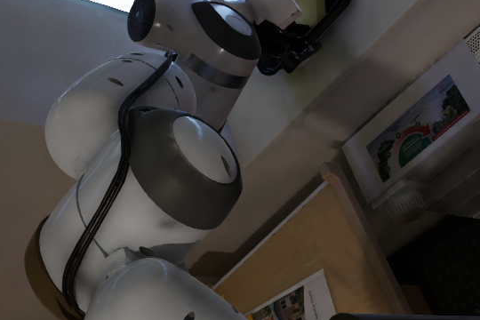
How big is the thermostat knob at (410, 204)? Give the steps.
Real span ≈ 6.0 cm
Edges: (389, 213), (423, 200)
Span in the image = √((423 - 389)² + (213 - 200)²) = 36 px
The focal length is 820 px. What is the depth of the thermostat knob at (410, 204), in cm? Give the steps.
Distance = focal length × real span / span in the image = 820 × 6.0 / 36 = 136.7 cm
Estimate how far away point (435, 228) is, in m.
1.883
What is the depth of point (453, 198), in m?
1.482
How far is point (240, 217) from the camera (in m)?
1.601
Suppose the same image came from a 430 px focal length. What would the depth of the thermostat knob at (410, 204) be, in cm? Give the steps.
Distance = focal length × real span / span in the image = 430 × 6.0 / 36 = 71.7 cm
